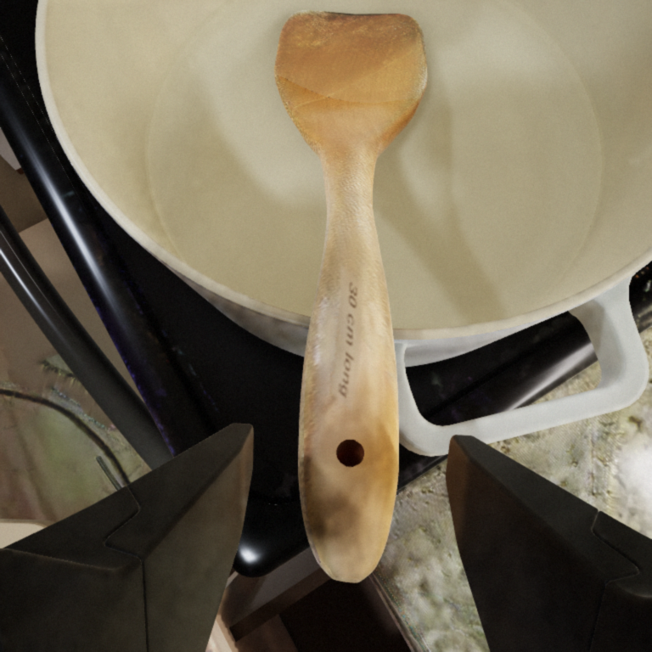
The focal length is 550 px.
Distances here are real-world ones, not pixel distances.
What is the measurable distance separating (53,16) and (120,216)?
0.282ft

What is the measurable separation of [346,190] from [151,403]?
5.92 inches

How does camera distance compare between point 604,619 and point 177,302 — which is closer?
point 604,619

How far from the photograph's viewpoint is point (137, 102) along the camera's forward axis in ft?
0.85

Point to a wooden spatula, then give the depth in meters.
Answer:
(362, 379), 0.125 meters

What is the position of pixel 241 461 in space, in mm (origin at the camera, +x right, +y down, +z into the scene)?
(-14, 23, 94)

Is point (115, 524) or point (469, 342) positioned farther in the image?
point (469, 342)

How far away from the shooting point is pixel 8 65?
31.9 centimetres

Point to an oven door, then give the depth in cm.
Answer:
(84,368), 33.9 cm

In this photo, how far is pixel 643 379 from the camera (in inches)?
6.32

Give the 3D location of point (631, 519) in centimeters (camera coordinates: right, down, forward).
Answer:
(17.4, 11.0, 31.2)

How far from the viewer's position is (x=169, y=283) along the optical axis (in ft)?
0.95

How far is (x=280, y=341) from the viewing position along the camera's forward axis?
216 millimetres

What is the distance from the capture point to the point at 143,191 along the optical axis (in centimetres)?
24.6

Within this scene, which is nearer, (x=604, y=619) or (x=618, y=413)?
(x=604, y=619)

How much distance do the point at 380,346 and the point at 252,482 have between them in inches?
6.16

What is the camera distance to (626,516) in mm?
313

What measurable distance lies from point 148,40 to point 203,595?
25.7 cm

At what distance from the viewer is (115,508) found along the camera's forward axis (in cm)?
6.8
